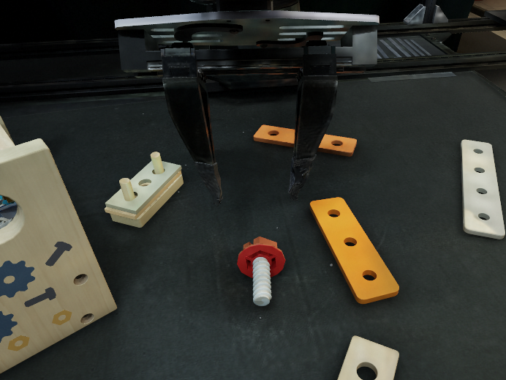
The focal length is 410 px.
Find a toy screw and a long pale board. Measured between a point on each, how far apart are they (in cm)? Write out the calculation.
Toy screw: pixel (262, 267), depth: about 27.9 cm
Long pale board: pixel (475, 183), depth: about 38.0 cm
Offset across the image: about 20.2 cm
Depth offset = 38.0 - 27.9 = 10.1 cm
Distance = sqrt(offset across the image^2 + depth offset^2) = sqrt(20.2^2 + 10.1^2) = 22.6 cm
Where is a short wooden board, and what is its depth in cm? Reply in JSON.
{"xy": [126, 215], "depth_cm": 33.6}
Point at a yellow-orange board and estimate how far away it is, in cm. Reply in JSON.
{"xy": [334, 228], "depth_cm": 33.3}
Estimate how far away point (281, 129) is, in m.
0.46
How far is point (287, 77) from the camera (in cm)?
52.3
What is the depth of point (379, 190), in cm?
38.3
